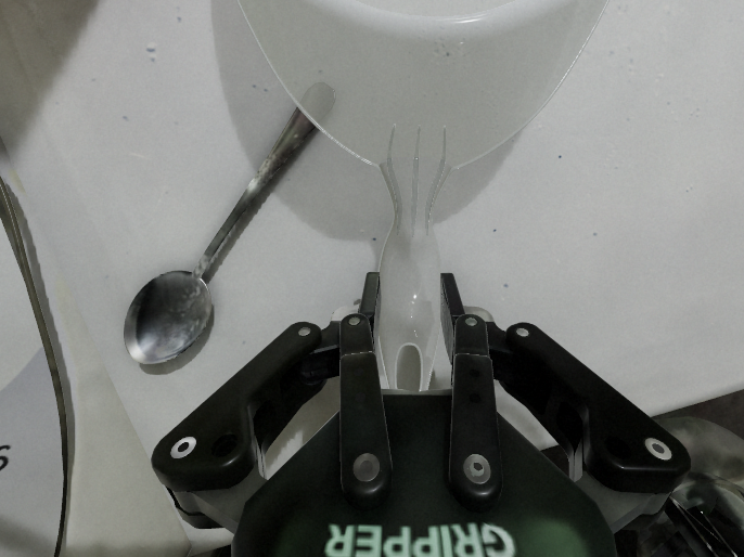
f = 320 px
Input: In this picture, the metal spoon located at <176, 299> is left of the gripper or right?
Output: left
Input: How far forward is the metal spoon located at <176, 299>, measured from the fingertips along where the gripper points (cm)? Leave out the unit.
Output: 0.9
